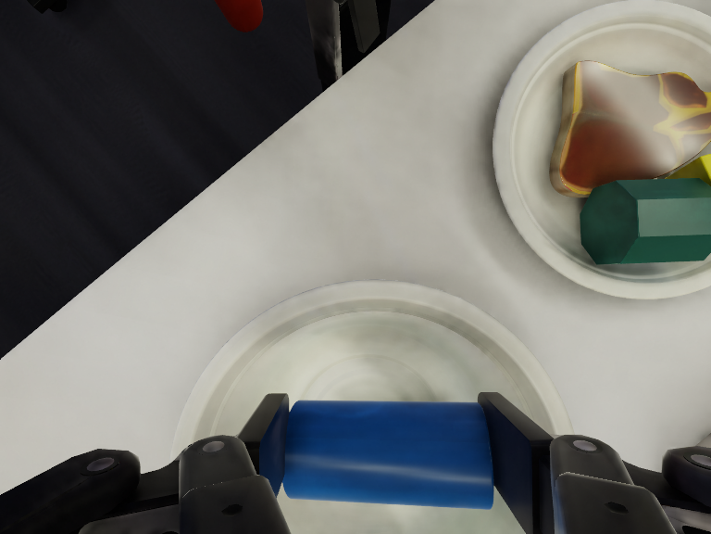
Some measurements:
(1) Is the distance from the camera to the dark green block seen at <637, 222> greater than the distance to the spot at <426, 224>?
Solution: nope
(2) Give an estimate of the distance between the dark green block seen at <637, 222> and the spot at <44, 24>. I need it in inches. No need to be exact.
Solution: My estimate is 53 inches.
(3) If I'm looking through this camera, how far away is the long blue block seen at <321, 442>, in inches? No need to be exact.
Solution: 4 inches or so.
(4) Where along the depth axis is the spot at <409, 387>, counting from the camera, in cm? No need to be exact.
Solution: 20 centimeters from the camera.
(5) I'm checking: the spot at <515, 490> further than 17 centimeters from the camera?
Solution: nope
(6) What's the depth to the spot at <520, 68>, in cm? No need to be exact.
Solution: Roughly 19 centimeters.
